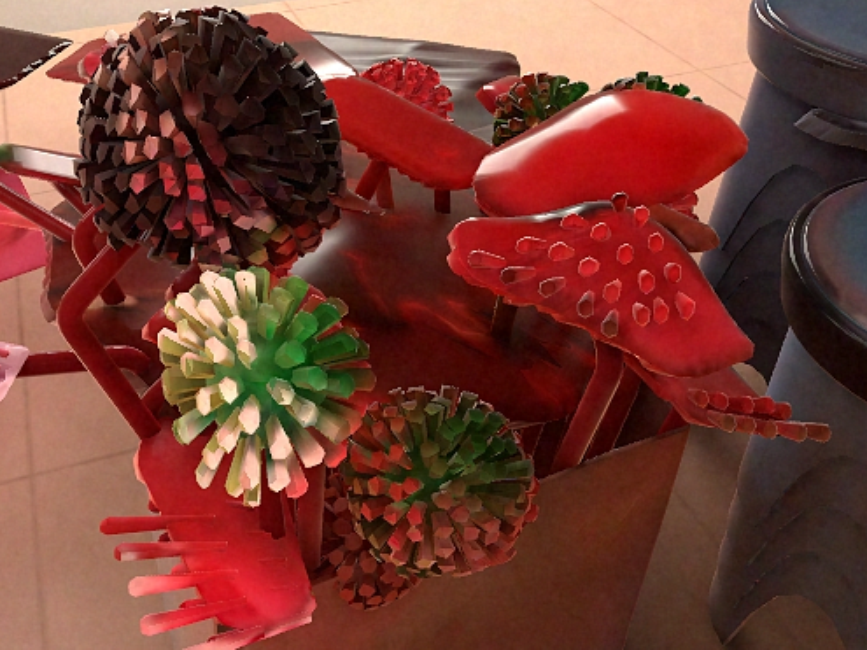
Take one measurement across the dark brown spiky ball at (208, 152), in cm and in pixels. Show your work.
Real size ≈ 17.1 cm
Endpoints: (57, 327), (297, 51)
Size in pixels = √((297 − 57)² + (327 − 51)²) = 366 px
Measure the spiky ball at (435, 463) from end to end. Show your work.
Real size ≈ 8.8 cm
Endpoints: (415, 387), (465, 576)
Size in pixels = √((465 − 415)² + (576 − 387)²) = 196 px
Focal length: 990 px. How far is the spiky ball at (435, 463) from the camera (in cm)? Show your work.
Distance = focal length × real size ÷ size in pixels = 990 × 8.8 ÷ 196 = 44.4 cm
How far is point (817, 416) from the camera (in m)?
0.664
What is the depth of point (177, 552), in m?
0.456
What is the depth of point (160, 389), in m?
0.529
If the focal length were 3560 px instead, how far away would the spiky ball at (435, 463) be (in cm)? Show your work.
Distance = focal length × real size ÷ size in pixels = 3560 × 8.8 ÷ 196 = 159.8 cm
